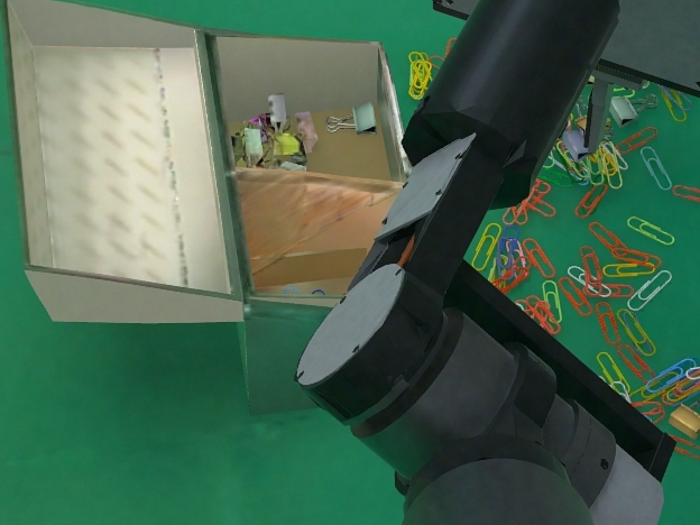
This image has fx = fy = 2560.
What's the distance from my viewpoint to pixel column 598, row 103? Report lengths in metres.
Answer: 1.32 m
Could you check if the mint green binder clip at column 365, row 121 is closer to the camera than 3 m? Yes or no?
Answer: yes
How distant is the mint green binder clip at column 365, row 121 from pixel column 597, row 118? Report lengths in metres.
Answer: 0.14 m
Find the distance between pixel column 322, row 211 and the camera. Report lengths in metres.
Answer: 1.33 m
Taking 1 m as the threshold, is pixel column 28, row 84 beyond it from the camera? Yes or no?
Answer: yes
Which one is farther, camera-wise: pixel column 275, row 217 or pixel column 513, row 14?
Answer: pixel column 275, row 217
